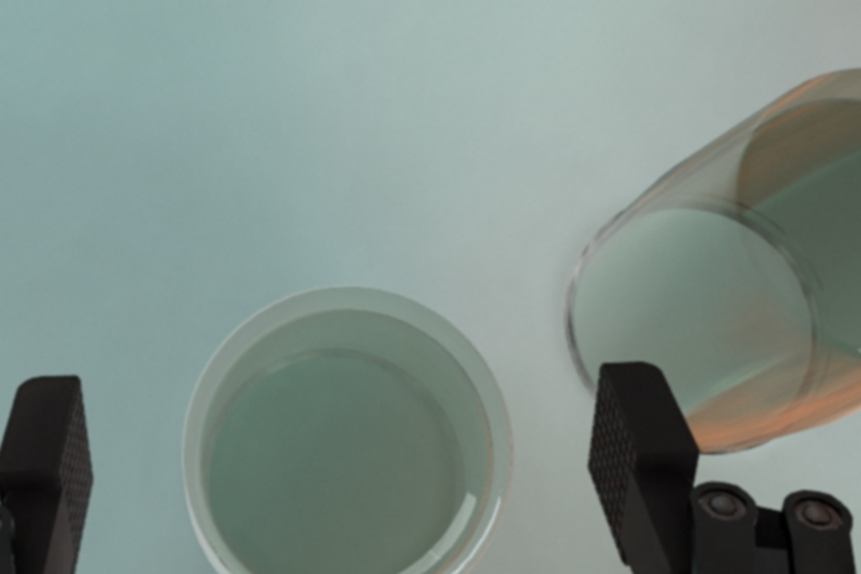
Give the lateral move that would center the gripper on the glass at x=313, y=442.
From here, 0.3 centimeters left.
what depth is the glass at x=313, y=442 at
18.7 centimeters from the camera.
Find the gripper-frame vertical offset from the pointing axis to the glass at x=313, y=442.
Roughly 1.8 centimeters down.
